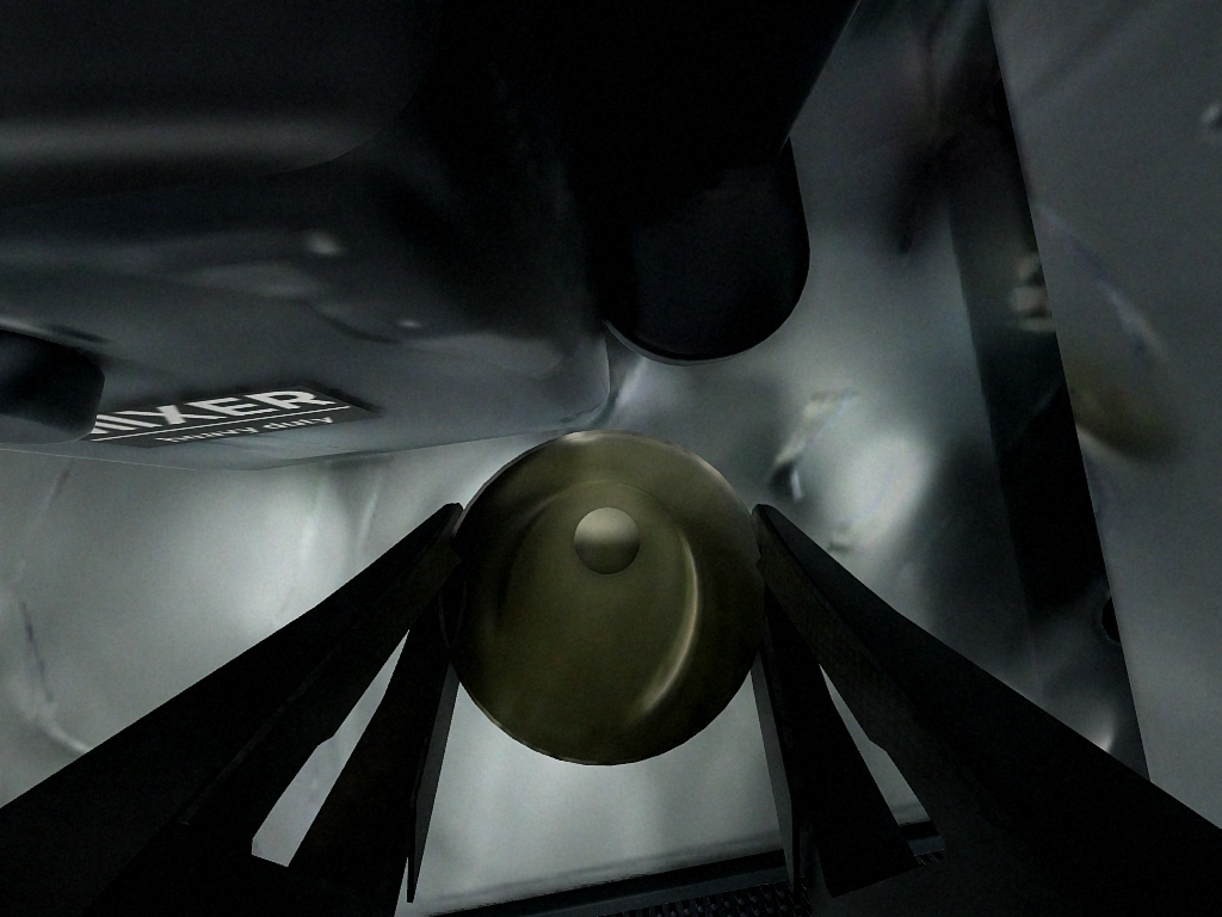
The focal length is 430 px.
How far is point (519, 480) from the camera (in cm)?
9.0
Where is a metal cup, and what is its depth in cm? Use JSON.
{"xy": [628, 595], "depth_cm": 13.0}
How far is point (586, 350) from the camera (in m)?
0.134
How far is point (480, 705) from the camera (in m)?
0.081
